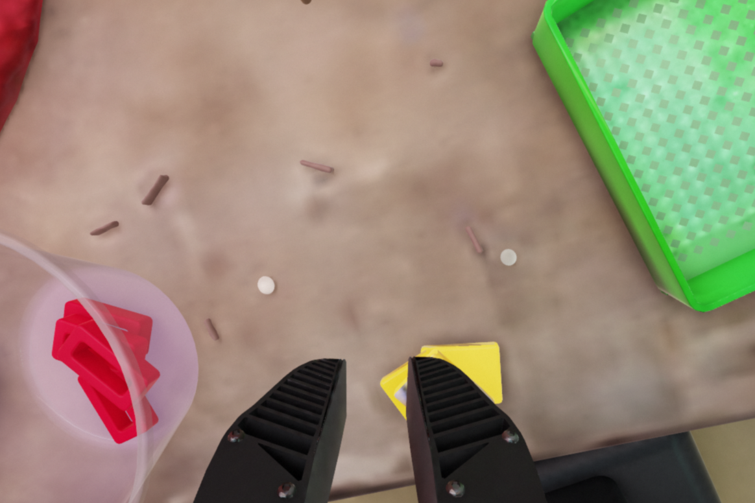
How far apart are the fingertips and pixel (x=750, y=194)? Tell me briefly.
Looks like 186mm.
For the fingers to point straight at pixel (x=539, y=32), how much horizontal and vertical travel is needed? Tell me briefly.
Roughly 68mm to the right and 117mm up.
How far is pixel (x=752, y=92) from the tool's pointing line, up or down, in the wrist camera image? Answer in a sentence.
Nudge it 93mm up.
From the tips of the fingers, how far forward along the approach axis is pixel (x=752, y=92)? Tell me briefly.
Something like 77mm.
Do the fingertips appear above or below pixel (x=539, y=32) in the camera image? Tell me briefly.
The fingertips appear below pixel (x=539, y=32) in the camera image.
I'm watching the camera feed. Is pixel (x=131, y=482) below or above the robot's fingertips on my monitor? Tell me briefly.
Pixel (x=131, y=482) appears below the robot's fingertips in the picture.
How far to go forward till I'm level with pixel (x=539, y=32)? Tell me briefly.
81mm from the fingertips.
